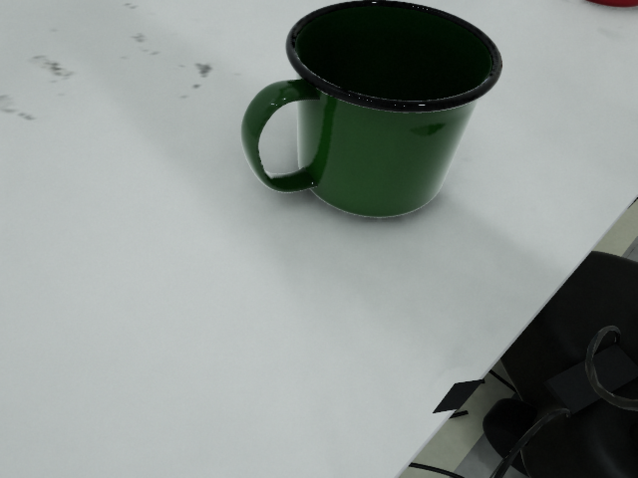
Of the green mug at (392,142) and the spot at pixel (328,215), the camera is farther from the spot at pixel (328,215).
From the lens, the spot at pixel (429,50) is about 0.205 meters away.
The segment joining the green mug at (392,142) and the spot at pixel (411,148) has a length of 0.010 meters.
